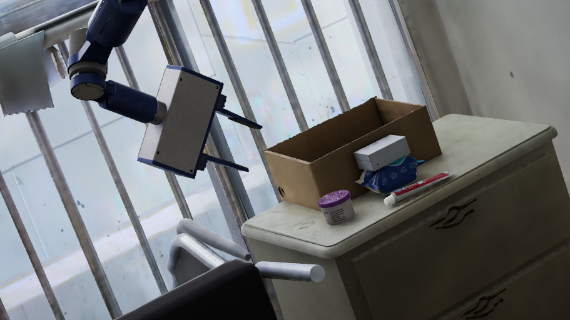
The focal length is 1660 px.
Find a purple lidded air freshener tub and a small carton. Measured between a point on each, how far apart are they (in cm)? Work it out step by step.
Purple lidded air freshener tub: pixel (348, 212), depth ≈ 305.5 cm
Small carton: pixel (381, 152), depth ≈ 311.0 cm
Gap across the image ≈ 12.7 cm
Depth gap = 311.0 - 305.5 = 5.5 cm
Straight-line distance = √(gap across the image² + depth gap²) = √(12.7² + 5.5²) = 13.8 cm
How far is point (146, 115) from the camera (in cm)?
245.7
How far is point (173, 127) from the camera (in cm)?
248.6
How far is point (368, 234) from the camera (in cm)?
298.9
